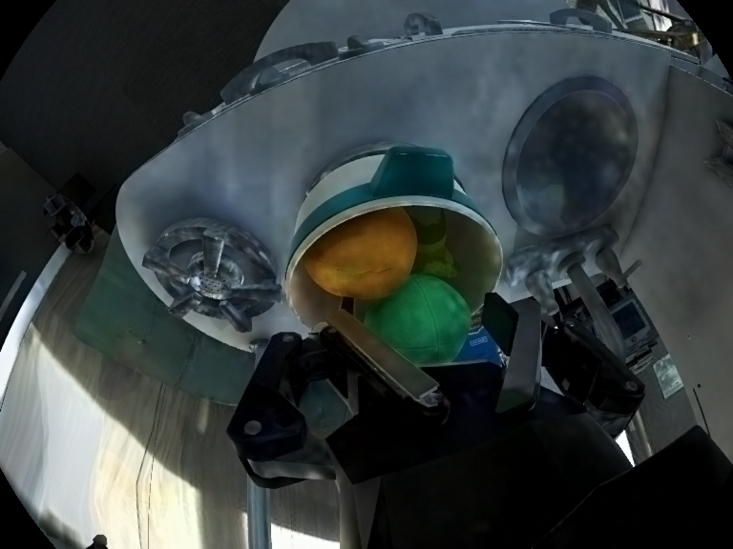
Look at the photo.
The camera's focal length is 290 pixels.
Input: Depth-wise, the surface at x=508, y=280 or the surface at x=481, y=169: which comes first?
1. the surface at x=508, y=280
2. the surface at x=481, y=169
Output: 2
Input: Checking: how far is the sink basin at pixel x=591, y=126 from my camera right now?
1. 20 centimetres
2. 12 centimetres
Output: 1
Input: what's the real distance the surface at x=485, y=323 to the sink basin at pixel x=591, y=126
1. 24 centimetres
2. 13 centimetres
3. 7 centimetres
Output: 1
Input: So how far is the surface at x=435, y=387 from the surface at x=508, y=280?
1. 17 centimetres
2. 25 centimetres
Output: 2
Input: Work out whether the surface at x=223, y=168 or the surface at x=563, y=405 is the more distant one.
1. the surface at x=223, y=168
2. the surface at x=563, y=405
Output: 1
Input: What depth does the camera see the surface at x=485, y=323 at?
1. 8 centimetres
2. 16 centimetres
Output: 2
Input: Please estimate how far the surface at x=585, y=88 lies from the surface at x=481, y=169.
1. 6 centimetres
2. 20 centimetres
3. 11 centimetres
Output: 3
